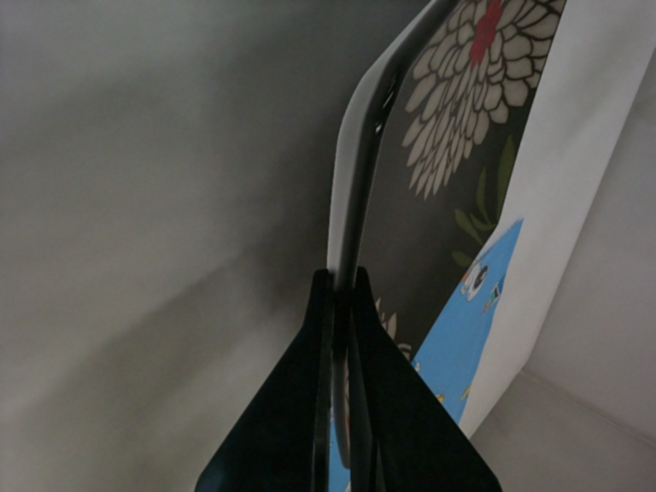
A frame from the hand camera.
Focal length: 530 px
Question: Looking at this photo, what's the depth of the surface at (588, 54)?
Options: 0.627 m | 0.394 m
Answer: 0.394 m

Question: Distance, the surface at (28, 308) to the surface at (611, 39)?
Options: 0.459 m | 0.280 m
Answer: 0.459 m

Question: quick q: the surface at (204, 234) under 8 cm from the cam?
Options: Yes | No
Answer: No

